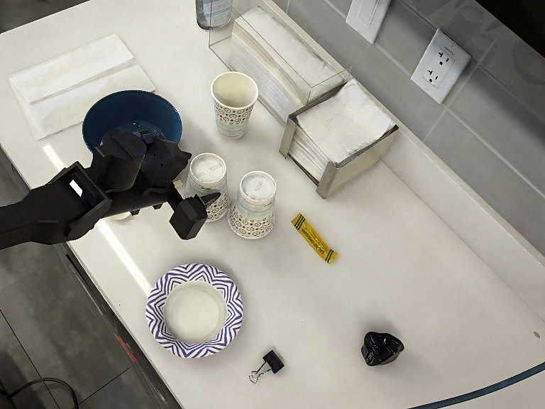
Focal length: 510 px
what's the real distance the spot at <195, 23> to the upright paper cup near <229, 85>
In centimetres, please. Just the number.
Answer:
27.7
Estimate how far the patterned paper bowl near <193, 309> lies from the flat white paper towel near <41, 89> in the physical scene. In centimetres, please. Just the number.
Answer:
54.4
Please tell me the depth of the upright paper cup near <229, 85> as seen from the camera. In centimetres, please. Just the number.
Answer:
97.7
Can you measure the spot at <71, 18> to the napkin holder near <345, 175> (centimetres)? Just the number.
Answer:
69.8
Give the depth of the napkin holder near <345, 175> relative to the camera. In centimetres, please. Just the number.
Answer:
94.6
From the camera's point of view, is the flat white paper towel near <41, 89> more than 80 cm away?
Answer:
yes
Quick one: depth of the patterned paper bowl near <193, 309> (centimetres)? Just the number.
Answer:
83.8
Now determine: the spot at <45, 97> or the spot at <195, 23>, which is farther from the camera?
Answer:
spot at <195, 23>
